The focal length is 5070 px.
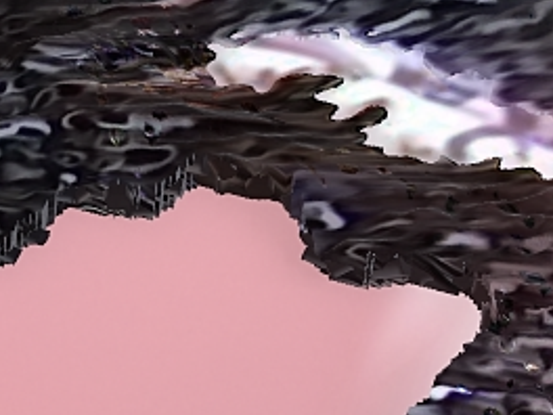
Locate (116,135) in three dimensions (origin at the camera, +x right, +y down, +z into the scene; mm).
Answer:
(-80, -36, 2535)

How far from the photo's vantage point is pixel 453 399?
2.46 meters

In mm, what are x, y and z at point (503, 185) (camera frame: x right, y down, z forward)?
(115, -11, 2569)

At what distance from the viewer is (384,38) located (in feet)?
8.62

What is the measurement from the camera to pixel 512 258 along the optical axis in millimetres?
2516

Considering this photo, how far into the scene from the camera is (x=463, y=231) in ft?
8.28

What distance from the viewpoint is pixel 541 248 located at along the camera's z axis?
2.53m

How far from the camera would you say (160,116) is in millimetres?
2545

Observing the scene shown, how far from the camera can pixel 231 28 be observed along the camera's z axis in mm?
2624

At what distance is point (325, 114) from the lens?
259.3 cm

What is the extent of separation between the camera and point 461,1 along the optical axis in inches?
103.98
